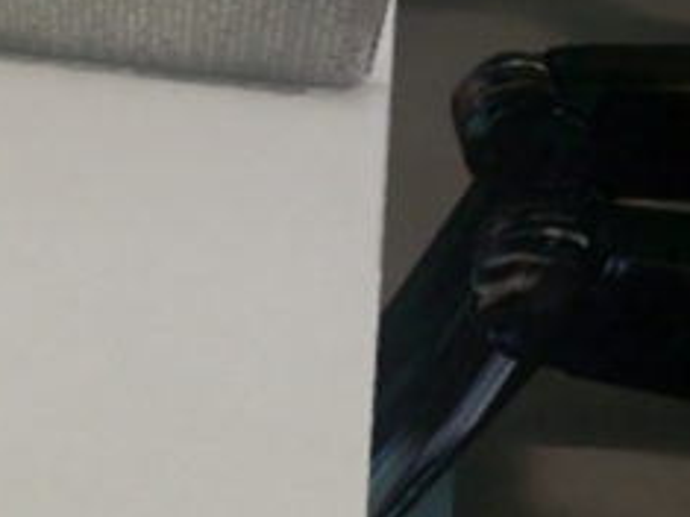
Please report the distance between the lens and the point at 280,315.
approximately 43.7cm
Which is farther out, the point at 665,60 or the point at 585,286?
the point at 665,60
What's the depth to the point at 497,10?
approximately 226.2cm
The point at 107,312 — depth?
approximately 42.8cm
